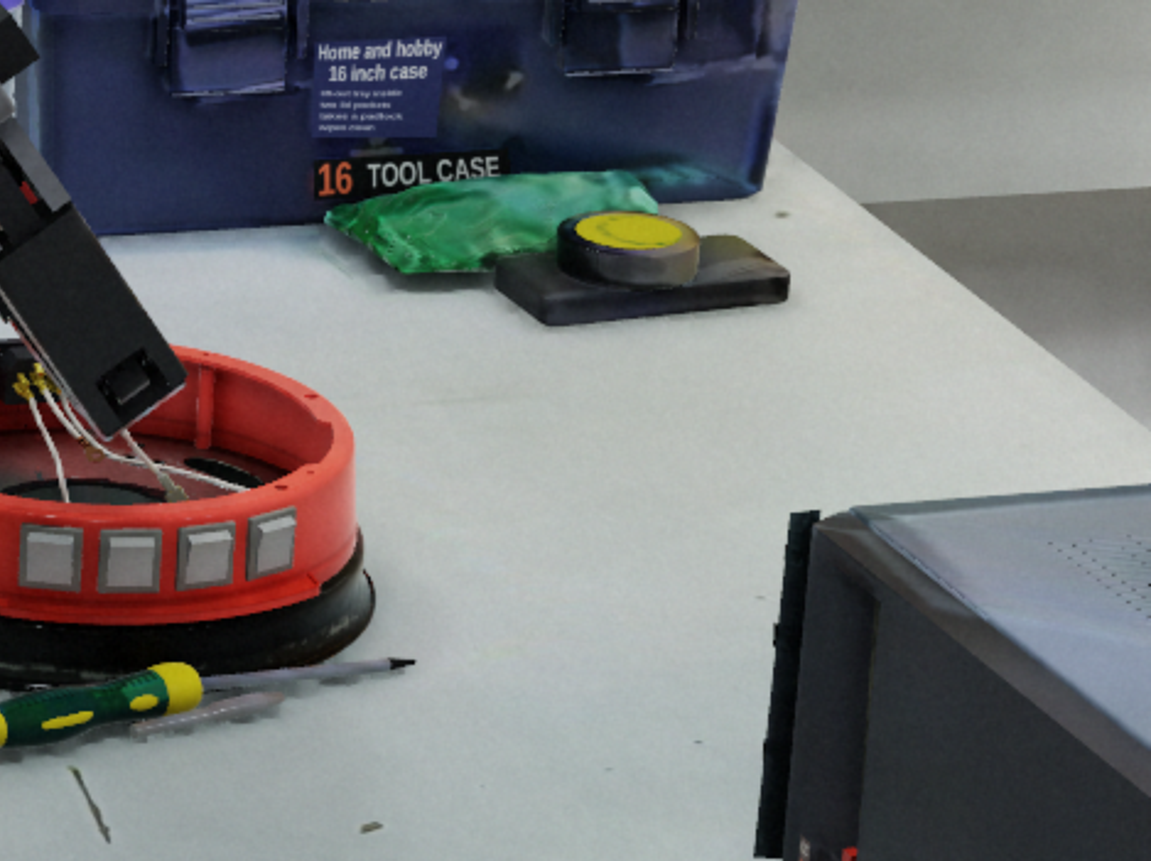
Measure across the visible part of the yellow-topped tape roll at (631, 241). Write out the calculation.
Physical size ≈ 6.6 cm
Opposite edges: (555, 250), (698, 250)
Size in the image = 698 - 555 = 143 px
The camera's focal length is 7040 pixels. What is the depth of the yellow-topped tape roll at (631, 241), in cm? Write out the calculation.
Depth = focal length × physical size / size in the image = 7040 × 6.6 / 143 = 324.9 cm
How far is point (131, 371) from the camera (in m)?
2.708
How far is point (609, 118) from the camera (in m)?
3.365
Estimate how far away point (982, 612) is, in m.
2.484
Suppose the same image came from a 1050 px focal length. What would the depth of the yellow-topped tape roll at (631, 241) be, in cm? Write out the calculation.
Depth = focal length × physical size / size in the image = 1050 × 6.6 / 143 = 48.5 cm
